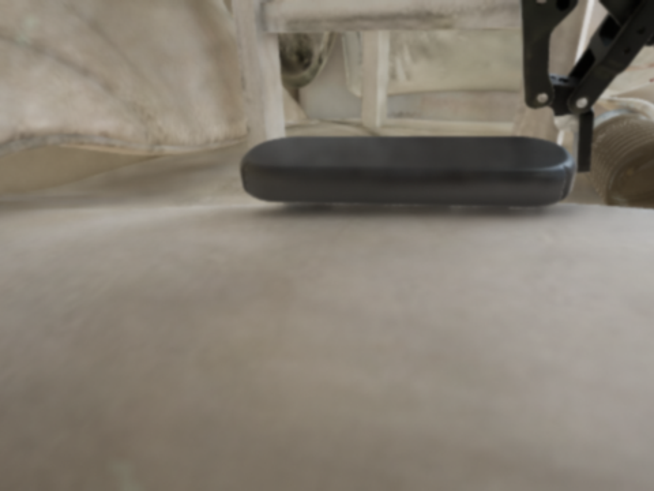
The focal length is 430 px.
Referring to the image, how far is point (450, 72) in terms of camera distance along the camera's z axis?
68.5 centimetres

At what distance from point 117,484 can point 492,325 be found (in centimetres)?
7.2

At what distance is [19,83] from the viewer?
0.729 feet

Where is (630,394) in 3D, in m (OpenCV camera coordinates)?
(0.049, 0.024, 0.067)

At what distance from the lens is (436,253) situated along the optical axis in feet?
0.350

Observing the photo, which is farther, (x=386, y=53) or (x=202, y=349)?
(x=386, y=53)

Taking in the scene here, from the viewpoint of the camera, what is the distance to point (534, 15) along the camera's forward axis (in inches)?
7.59

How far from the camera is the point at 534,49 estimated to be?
202 mm

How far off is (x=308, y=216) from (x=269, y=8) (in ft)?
1.012

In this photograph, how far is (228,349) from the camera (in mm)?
90

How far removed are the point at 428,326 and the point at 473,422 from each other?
0.070ft

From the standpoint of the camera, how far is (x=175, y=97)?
0.360 meters

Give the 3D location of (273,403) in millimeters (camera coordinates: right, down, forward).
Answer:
(-10, 28, 79)

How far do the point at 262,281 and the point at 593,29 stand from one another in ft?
1.595

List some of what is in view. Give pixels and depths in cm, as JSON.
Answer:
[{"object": "dark grey oblong case", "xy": [270, 175], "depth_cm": 14.0}]

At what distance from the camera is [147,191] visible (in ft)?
1.216

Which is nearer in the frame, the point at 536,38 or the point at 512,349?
the point at 512,349

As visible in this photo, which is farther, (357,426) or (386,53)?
(386,53)
